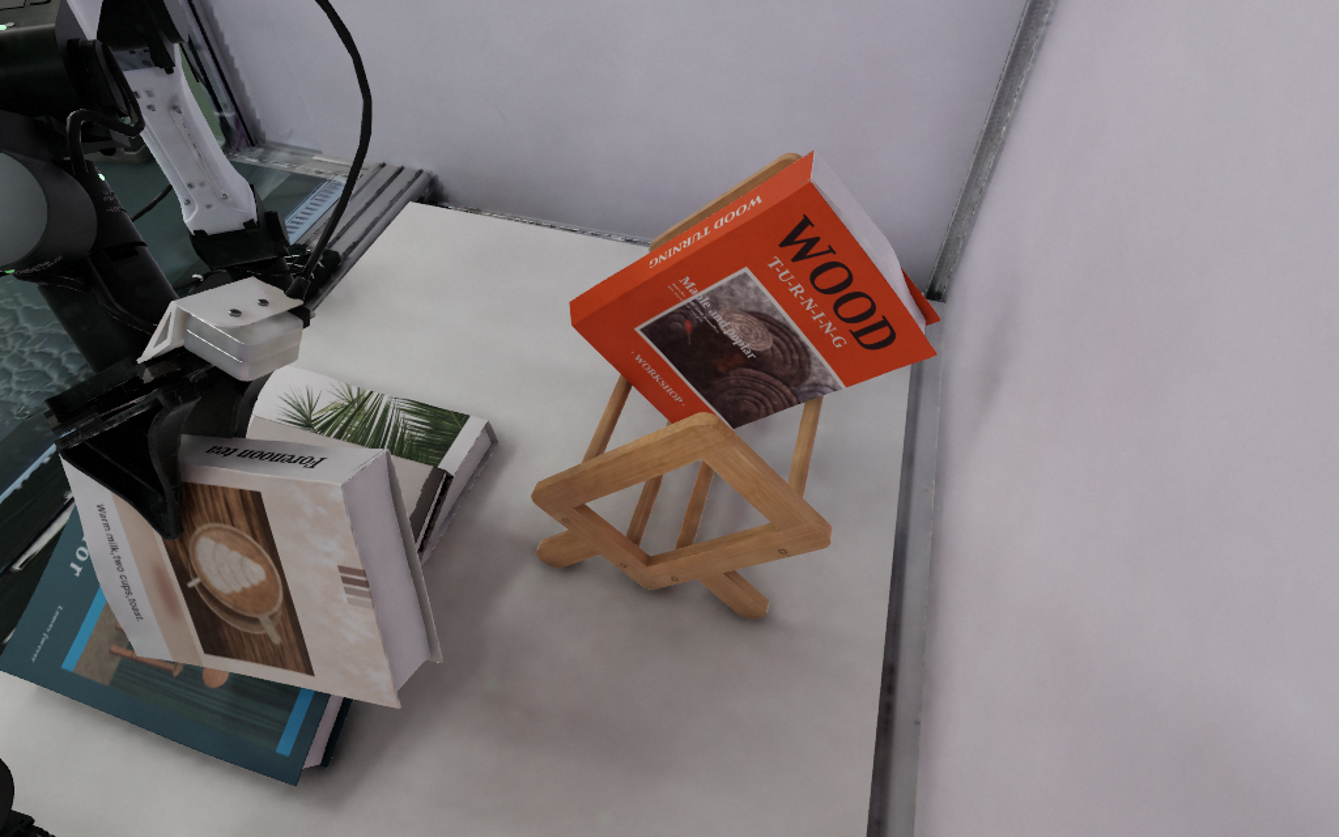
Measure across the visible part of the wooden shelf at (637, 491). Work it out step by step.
True size: about 21.8 cm
Edge pixels: (538, 481), (814, 509)
Size in pixels = sqrt((814 - 538)^2 + (509 - 481)^2) = 277 px
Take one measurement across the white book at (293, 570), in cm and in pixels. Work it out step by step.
True size: about 22.5 cm
Edge pixels: (90, 555), (423, 581)
Size in pixels = sqrt((423 - 90)^2 + (581 - 555)^2) = 334 px
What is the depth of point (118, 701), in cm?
58.3
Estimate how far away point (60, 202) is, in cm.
35.7
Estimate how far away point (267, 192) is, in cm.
107.9
